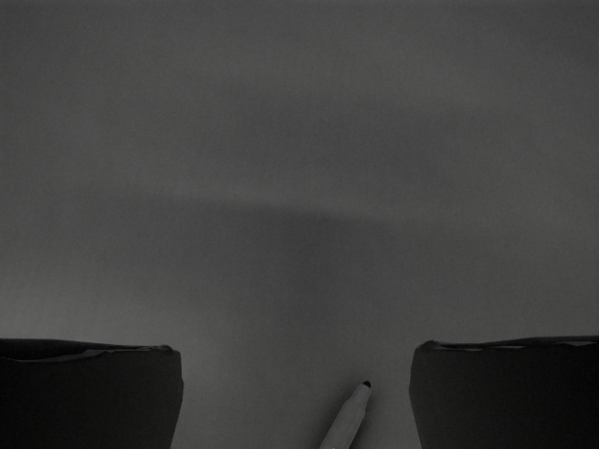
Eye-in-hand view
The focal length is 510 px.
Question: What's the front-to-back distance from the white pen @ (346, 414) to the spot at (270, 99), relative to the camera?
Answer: Around 7.8 cm

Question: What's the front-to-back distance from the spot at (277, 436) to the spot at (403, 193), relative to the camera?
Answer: Around 6.8 cm

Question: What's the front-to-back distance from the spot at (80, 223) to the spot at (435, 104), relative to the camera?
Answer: Around 8.3 cm

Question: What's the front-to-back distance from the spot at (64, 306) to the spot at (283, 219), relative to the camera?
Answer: Around 4.0 cm

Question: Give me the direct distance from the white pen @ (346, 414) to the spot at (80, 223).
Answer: Around 12.3 cm

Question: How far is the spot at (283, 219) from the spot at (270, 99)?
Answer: Around 6.9 cm

